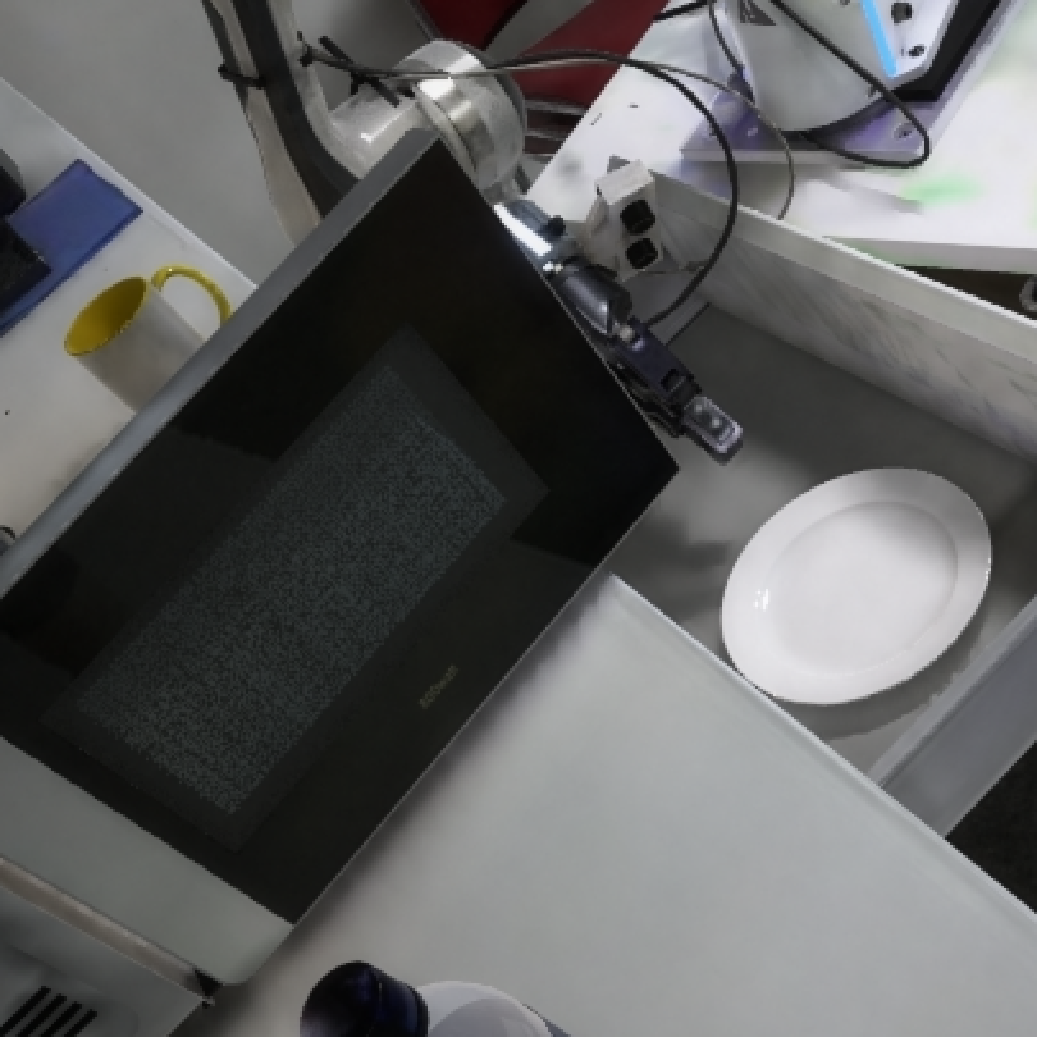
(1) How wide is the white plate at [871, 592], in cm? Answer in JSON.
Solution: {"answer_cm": 18.9}
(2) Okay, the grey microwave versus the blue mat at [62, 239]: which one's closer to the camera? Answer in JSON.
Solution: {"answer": "grey microwave"}
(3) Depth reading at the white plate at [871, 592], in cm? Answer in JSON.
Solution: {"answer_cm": 94.9}
